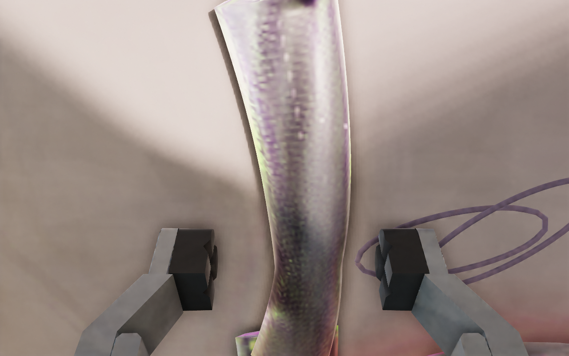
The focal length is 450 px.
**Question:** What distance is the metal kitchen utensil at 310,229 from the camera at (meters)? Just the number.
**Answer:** 0.139

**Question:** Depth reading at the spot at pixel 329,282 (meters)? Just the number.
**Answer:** 0.147

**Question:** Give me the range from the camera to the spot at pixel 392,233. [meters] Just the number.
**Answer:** 0.126

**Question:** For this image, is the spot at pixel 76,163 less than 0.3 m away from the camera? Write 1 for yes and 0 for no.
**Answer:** 1

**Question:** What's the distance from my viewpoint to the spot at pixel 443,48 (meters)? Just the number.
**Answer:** 0.133

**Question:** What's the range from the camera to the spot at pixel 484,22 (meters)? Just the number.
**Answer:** 0.130

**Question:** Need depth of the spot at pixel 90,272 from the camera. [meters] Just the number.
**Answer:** 0.156

